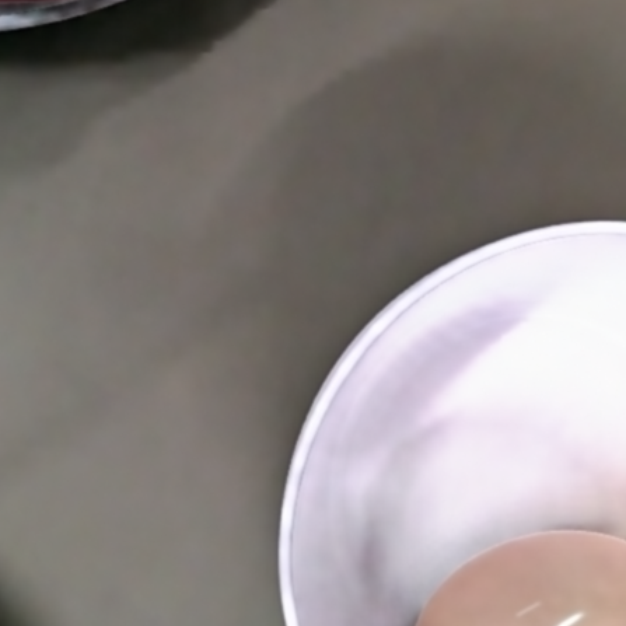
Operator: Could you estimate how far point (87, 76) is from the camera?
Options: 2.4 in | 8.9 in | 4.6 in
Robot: 8.9 in
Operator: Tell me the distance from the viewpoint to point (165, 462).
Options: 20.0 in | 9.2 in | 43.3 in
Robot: 9.2 in
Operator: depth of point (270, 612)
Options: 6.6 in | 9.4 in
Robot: 9.4 in
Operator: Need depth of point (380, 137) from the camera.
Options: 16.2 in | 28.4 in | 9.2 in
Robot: 9.2 in
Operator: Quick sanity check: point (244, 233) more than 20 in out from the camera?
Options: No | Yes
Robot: No
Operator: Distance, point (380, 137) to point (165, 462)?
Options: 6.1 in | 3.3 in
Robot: 3.3 in
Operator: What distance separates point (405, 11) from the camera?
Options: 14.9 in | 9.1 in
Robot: 9.1 in
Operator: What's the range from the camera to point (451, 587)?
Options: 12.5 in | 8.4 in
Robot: 8.4 in
